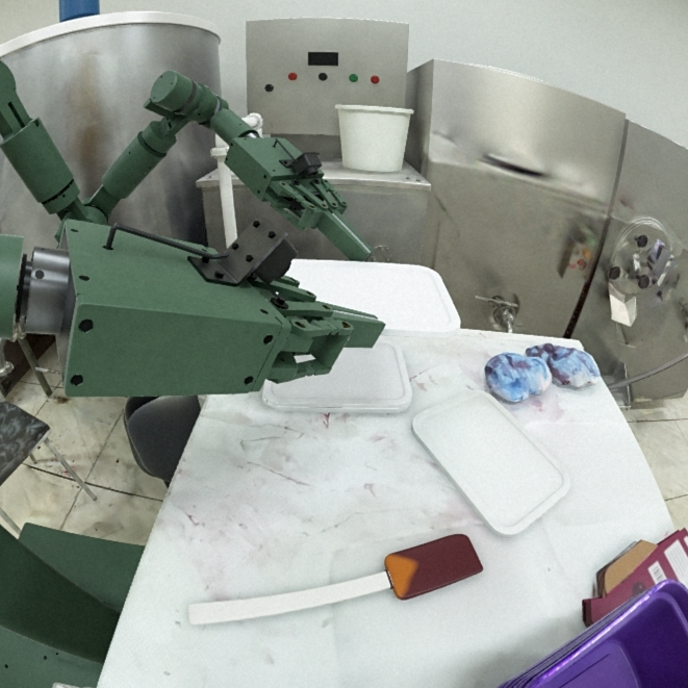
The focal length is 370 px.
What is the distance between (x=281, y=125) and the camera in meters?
1.120

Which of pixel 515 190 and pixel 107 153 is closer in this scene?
pixel 107 153

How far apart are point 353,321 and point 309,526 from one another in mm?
194

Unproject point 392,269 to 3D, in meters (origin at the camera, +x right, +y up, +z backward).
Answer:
(0.055, 0.082, -0.405)

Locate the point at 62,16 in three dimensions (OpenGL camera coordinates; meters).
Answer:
(-0.985, 1.270, -0.714)

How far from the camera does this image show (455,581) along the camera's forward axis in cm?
26.8

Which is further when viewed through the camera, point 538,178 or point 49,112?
point 538,178

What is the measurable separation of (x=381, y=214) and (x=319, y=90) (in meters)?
0.509

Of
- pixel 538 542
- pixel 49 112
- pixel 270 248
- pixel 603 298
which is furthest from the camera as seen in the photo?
pixel 603 298

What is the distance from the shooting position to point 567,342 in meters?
0.585

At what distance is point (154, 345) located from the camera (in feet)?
0.402

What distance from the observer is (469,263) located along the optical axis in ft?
3.932

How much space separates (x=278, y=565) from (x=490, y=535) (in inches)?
7.93

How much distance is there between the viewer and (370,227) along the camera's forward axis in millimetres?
1037

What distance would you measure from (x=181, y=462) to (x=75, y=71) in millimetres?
1042

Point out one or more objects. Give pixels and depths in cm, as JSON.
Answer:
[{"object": "spatula", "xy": [440, 558], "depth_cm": 28.5}]

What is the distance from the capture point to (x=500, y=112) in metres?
0.902

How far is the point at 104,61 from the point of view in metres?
0.653
